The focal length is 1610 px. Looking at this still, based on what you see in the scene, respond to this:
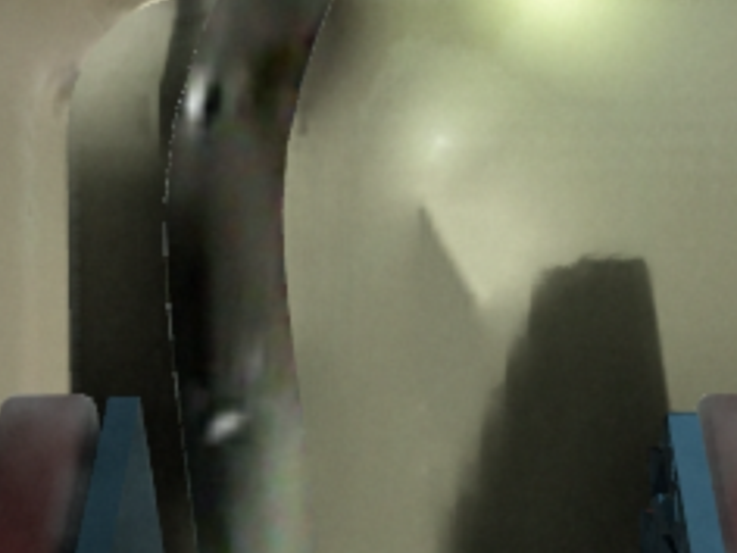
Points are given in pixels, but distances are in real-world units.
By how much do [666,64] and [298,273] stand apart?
35 millimetres

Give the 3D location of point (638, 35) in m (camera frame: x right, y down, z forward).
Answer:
(0.022, -0.020, 0.132)

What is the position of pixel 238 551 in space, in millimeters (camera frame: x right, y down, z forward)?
(-10, 22, 126)

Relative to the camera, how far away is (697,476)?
0.10m

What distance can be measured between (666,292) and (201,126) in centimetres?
4.0

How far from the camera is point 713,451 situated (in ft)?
0.32

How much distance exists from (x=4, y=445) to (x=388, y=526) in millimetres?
38

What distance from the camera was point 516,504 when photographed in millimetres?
128

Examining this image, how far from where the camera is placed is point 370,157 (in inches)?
5.16

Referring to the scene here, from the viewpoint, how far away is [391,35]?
0.13 meters

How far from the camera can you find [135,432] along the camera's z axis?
0.332 ft

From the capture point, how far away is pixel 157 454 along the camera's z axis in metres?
0.13

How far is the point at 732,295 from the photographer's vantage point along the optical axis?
12.9cm

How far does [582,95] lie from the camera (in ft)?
0.43

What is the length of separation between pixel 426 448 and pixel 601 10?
0.04 metres

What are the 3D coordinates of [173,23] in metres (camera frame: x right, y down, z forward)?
(-0.016, -0.021, 0.133)
